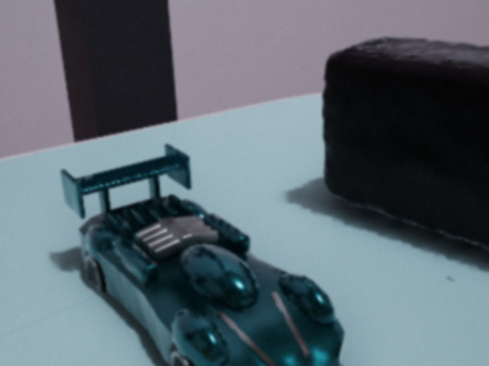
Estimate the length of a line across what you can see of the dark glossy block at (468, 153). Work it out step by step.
Physical size: about 4.3 cm
Edges: (460, 238), (480, 45)
Size in pixels = sqrt((480 - 460)^2 + (238 - 45)^2) = 194 px
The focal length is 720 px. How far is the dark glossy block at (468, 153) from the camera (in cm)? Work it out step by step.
Distance from the camera = focal length * physical size / size in pixels = 720 * 4.3 / 194 = 16.0 cm
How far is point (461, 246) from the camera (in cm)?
16.0
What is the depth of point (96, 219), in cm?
16.3
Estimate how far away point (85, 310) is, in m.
0.149
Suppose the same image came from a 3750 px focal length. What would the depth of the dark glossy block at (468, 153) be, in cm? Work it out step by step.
Distance from the camera = focal length * physical size / size in pixels = 3750 * 4.3 / 194 = 83.1 cm
